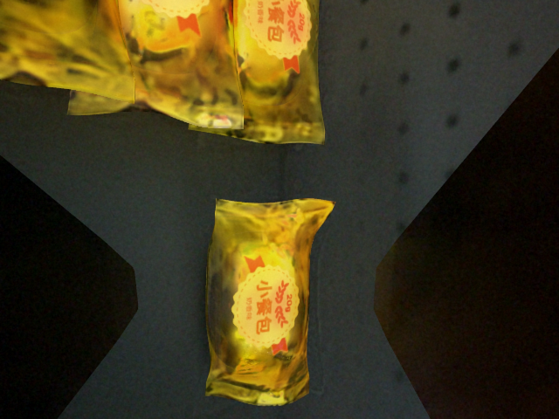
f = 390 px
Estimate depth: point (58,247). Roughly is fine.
7 cm
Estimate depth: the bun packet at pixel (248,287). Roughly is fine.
19 cm
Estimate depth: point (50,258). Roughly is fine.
6 cm
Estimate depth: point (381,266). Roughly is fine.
9 cm
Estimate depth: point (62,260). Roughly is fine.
7 cm
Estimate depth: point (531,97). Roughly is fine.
4 cm
